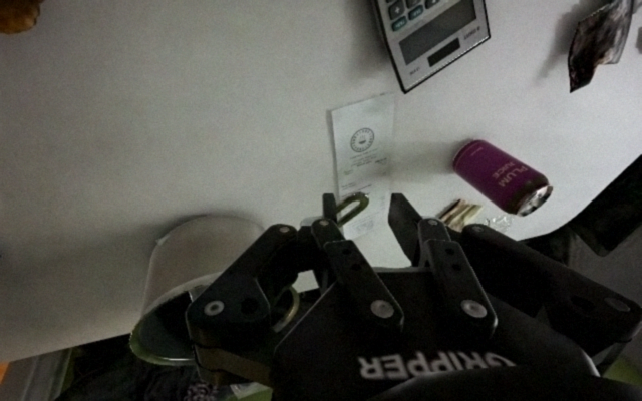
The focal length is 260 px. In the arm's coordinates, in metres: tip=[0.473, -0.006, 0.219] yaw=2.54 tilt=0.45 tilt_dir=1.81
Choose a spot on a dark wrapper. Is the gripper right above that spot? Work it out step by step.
Dark wrapper: at (599, 35)
Where the gripper would land: (292, 112)
Offset right in the picture: about 0.413 m
Offset up in the picture: about 0.061 m
Picture right, in the arm's axes = (cos(yaw), sin(yaw)) = (cos(2.54), sin(2.54)) = (-0.824, 0.566)
Picture up, in the arm's axes = (-sin(yaw), cos(yaw)) = (-0.566, -0.824)
Move = offset right * picture right + offset up * picture up = 0.413 * (-0.824, 0.566) + 0.061 * (-0.566, -0.824) = (-0.375, 0.183) m
New position = tip + move = (0.473, -0.006) + (-0.375, 0.183) = (0.098, 0.177) m
Length of the move = sqrt((-0.375)^2 + 0.183^2) = 0.417 m
Lined up (within 0.02 m)? 0.417 >= 0.02, so no
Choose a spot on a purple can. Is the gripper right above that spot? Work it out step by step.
Purple can: at (533, 189)
Where the gripper would land: (292, 112)
Offset right in the picture: about 0.280 m
Offset up in the picture: about -0.088 m
Picture right, in the arm's axes = (cos(yaw), sin(yaw)) = (cos(2.54), sin(2.54)) = (-0.824, 0.566)
Picture up, in the arm's axes = (-sin(yaw), cos(yaw)) = (-0.566, -0.824)
Move = offset right * picture right + offset up * picture up = 0.280 * (-0.824, 0.566) + (-0.088) * (-0.566, -0.824) = (-0.181, 0.231) m
New position = tip + move = (0.473, -0.006) + (-0.181, 0.231) = (0.292, 0.225) m
Length of the move = sqrt((-0.181)^2 + 0.231^2) = 0.293 m
Lined up (within 0.02 m)? 0.293 >= 0.02, so no
